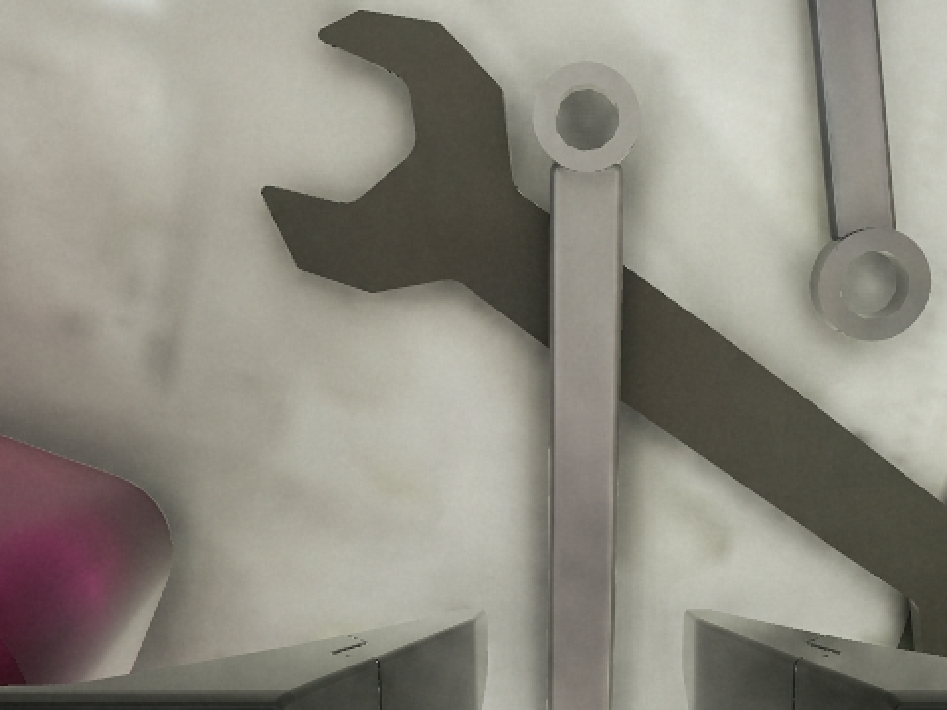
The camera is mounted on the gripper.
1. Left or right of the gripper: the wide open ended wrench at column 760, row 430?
My answer: right.
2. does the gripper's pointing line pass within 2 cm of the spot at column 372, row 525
nope
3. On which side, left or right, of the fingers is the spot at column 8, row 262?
Pretty sure it's left.
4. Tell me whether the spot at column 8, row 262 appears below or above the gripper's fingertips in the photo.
The spot at column 8, row 262 appears above the gripper's fingertips in the photo.
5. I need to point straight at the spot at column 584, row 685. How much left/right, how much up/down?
Adjust 0.0 cm left and 1.3 cm down.
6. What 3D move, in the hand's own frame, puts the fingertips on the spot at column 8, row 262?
Shift 9.3 cm left, 5.7 cm up and 1.5 cm forward.
